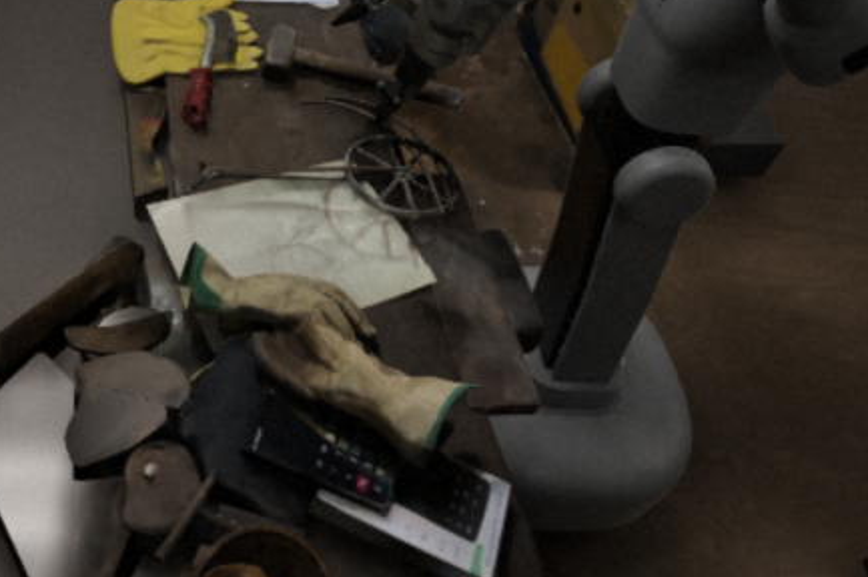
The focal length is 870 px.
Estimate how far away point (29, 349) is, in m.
0.885
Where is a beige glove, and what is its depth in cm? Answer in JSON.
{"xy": [353, 379], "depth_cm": 82.9}
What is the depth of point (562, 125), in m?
2.841
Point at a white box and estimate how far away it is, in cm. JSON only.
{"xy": [462, 541], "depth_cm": 82.0}
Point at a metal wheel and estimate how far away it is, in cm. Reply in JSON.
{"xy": [399, 171], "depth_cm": 118.5}
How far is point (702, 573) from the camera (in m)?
1.827
